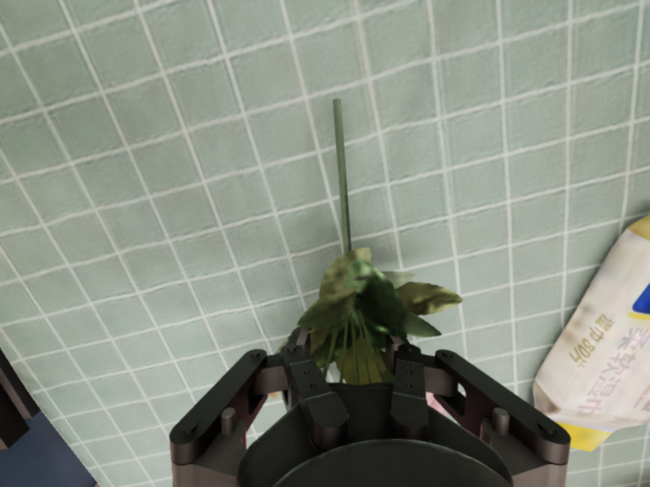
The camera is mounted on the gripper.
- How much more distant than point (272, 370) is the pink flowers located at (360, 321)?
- 3.1 cm.
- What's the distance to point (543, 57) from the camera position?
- 18.6 cm.
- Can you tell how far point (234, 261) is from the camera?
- 22.9 cm.
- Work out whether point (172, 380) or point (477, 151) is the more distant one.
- Point (172, 380).
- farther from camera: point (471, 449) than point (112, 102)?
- No.
